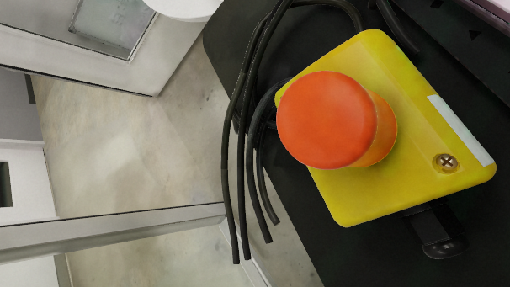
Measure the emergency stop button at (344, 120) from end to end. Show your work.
Physical size ≈ 4.8 cm
Endpoints: (276, 120), (396, 120)
Size in pixels = 396 - 276 = 120 px
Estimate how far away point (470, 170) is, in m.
0.110
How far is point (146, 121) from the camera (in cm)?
197.1
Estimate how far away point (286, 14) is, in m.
0.244
